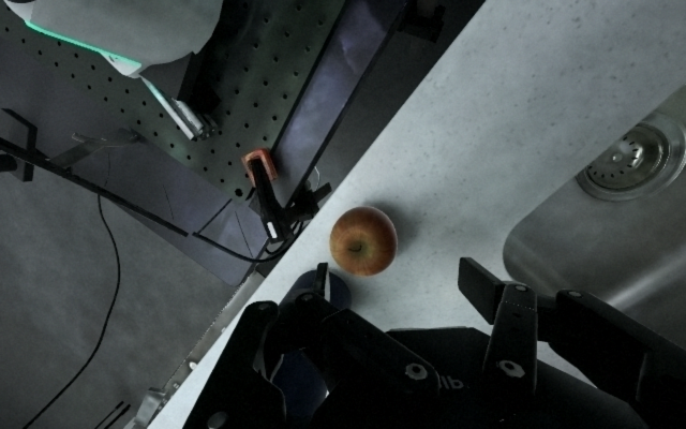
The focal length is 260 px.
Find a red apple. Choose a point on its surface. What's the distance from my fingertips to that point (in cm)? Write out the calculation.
Where the fingertips would meet: pixel (390, 267), depth ≈ 17.0 cm
Red apple: pixel (373, 242), depth ≈ 21.4 cm
Ahead = object depth - fingertip depth = 21.4 - 17.0 = 4.4 cm
Right of the fingertips ≈ -0.6 cm
Down from the fingertips ≈ -1.1 cm
Straight-line distance = √(ahead² + right² + down²) = √(4.4² + (-0.6)² + (-1.1)²) = 4.6 cm
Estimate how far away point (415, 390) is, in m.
0.063
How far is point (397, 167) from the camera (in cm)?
24.4
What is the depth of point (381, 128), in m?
1.063
